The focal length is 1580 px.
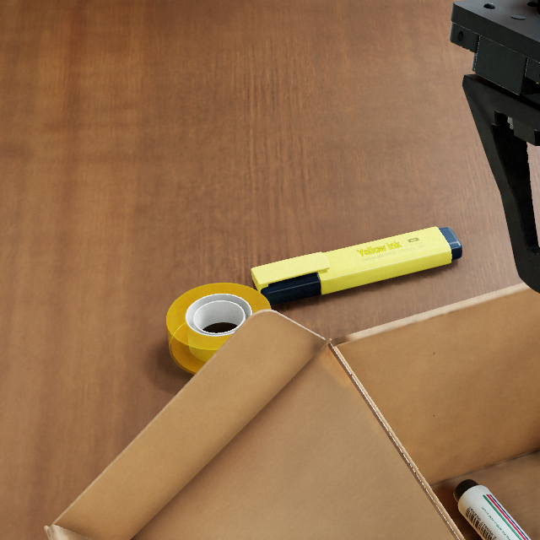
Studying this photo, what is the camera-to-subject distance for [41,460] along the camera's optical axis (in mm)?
762

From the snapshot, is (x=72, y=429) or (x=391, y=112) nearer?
(x=72, y=429)

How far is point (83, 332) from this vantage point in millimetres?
837

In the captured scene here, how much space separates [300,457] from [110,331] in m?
0.221

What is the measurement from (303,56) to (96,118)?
0.486 ft

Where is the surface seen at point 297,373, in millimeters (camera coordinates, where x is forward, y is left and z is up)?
(668, -12, -44)

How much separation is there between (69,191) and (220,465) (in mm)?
318

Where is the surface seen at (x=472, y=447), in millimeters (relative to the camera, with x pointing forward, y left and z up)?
(726, -93, -82)

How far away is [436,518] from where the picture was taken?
582 mm

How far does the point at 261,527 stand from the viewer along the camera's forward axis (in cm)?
63.9

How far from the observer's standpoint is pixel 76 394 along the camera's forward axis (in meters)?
0.798

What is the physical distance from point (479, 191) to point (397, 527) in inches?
14.35

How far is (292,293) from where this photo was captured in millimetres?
840

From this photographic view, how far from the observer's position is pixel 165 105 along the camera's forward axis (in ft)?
3.342

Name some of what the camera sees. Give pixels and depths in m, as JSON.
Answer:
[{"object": "white marker", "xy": [491, 519], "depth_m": 0.688}, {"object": "yellow highlighter", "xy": [371, 258], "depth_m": 0.851}]

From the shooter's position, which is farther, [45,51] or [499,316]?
[45,51]

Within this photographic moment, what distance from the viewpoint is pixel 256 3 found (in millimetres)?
1122

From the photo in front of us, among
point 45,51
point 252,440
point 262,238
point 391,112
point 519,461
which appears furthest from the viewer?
point 45,51
